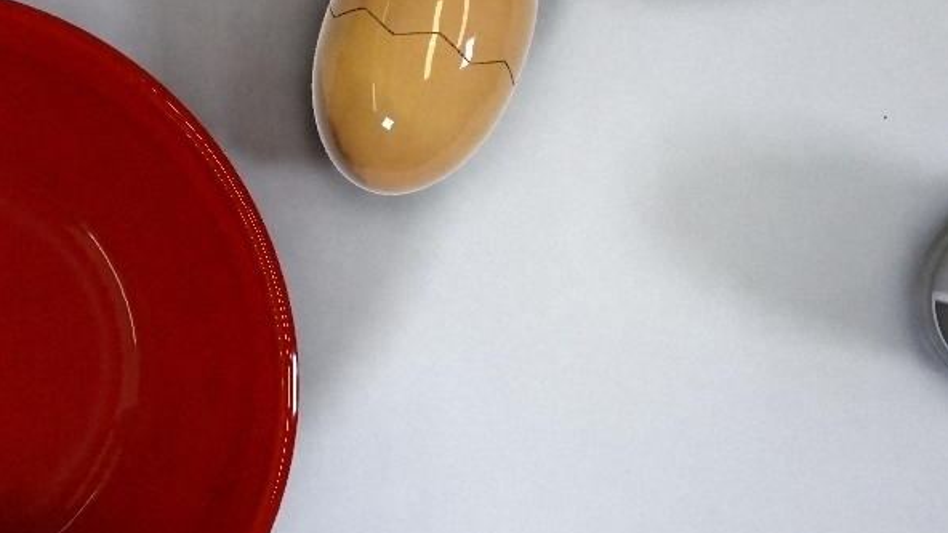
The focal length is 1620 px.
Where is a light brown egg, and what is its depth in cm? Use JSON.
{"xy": [383, 98], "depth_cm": 33.5}
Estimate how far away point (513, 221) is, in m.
0.379
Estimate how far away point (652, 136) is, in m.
0.375
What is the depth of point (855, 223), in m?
0.374
